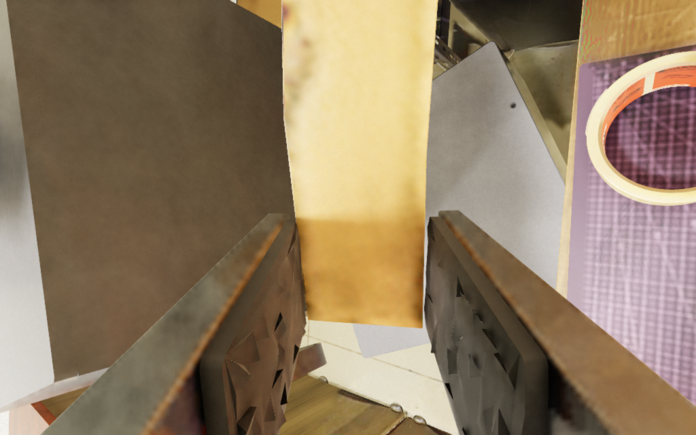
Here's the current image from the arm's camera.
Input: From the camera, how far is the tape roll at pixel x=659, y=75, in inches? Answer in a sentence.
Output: From where the picture was taken, the tape roll at pixel x=659, y=75 is about 9.8 inches away.
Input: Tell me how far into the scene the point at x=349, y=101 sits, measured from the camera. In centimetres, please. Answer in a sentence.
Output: The distance from the camera to the point at x=349, y=101 is 6.4 centimetres.
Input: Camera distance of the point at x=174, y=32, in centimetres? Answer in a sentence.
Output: The point at x=174, y=32 lies at roughly 27.6 centimetres from the camera.
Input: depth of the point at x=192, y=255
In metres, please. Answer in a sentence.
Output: Relative to the camera, the point at x=192, y=255 sits at a depth of 0.217 metres.
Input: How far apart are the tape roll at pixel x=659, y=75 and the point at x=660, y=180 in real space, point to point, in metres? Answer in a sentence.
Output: The estimated distance from the point at x=660, y=180 to the tape roll at pixel x=659, y=75 is 0.075 metres.
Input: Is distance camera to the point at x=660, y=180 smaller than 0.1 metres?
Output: No
